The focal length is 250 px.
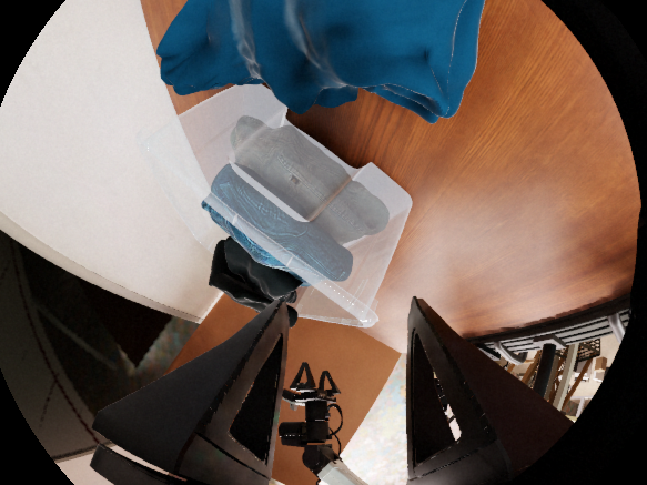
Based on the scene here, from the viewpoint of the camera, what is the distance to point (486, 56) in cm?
9.8

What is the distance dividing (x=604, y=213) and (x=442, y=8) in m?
0.199

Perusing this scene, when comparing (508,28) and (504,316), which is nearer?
(508,28)

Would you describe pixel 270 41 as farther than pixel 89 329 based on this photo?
No

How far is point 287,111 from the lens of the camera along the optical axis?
243mm

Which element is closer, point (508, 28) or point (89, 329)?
point (508, 28)

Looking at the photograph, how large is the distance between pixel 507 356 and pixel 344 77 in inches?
19.12

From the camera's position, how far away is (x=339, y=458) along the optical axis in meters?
0.427

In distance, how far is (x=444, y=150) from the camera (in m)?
0.177

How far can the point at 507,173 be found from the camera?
0.153 m

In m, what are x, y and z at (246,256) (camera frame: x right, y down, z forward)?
(-0.102, 0.019, 0.320)

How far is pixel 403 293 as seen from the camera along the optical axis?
1.480 ft

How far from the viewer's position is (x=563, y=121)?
9.2 cm

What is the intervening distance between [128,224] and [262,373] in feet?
1.747

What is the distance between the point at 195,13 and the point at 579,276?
430 millimetres

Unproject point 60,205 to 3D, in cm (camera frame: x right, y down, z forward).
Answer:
(-44.7, -5.8, 24.4)

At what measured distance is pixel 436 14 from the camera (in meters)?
0.063
